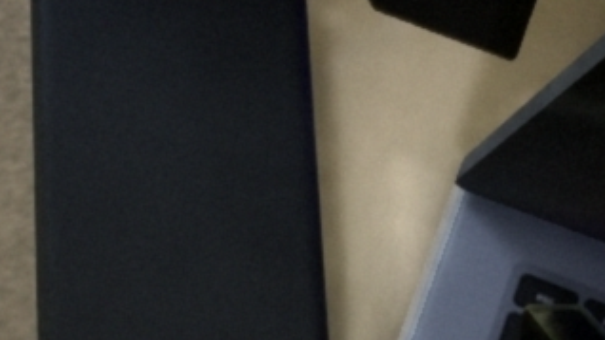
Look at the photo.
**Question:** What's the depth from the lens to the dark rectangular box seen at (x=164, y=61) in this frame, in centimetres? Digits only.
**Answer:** 31.3

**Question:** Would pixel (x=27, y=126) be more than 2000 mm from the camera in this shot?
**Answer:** No.

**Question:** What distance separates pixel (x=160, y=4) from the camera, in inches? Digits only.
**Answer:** 12.4

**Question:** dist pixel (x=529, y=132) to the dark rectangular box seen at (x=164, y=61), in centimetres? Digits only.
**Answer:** 9.7

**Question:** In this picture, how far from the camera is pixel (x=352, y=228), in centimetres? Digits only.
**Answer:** 35.8

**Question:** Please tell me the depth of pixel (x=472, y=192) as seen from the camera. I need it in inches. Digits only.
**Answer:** 13.4

